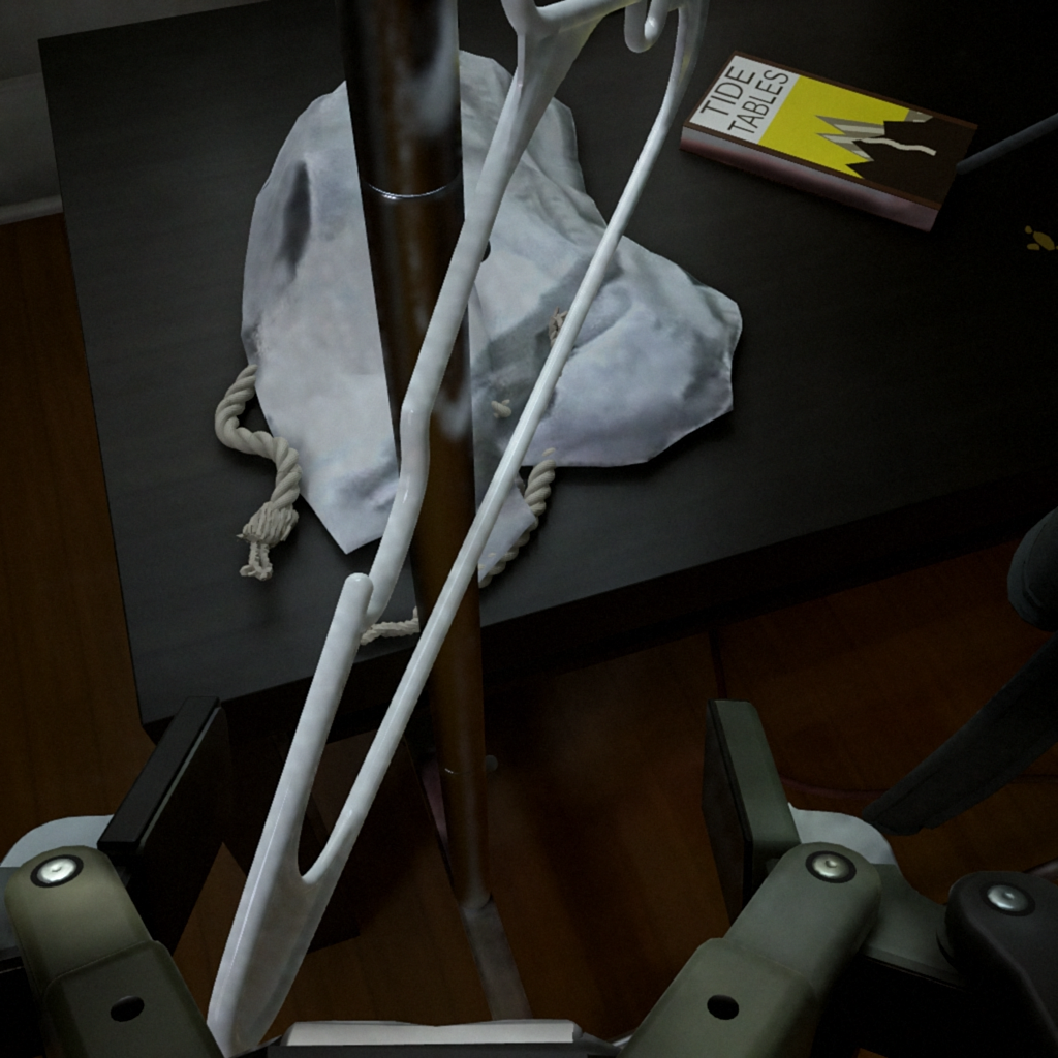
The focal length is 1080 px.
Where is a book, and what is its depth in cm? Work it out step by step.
Pixel: (784, 134)
Edges: (702, 95), (954, 179)
Apparent size = sqrt((954 - 702)^2 + (179 - 95)^2) = 266 px
Physical size ≈ 17.1 cm
Distance from the camera = focal length * physical size / apparent size = 1080 * 17.1 / 266 = 69.4 cm
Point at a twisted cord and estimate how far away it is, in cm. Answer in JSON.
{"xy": [534, 501], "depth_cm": 54.5}
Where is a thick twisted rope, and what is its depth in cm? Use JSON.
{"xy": [267, 526], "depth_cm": 52.4}
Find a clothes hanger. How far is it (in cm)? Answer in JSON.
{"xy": [266, 928], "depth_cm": 22.8}
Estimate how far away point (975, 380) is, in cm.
60.8
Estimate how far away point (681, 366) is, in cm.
58.2
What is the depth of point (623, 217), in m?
0.39
